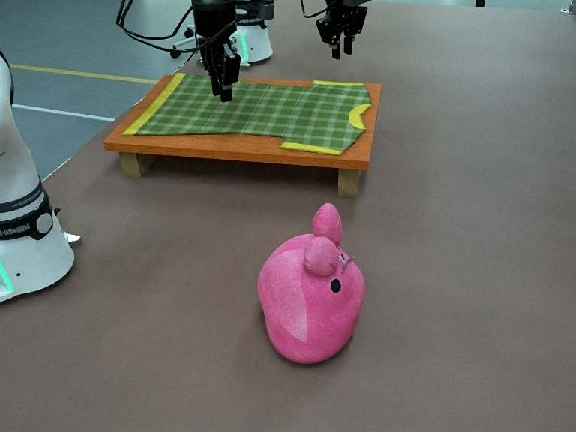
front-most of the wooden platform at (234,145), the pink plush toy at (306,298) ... The pink plush toy
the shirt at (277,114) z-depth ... 1256 mm
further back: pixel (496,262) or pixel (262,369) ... Pixel (496,262)
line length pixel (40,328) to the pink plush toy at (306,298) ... 449 mm
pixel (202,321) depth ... 910 mm
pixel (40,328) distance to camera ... 907 mm
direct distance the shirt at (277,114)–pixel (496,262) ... 553 mm
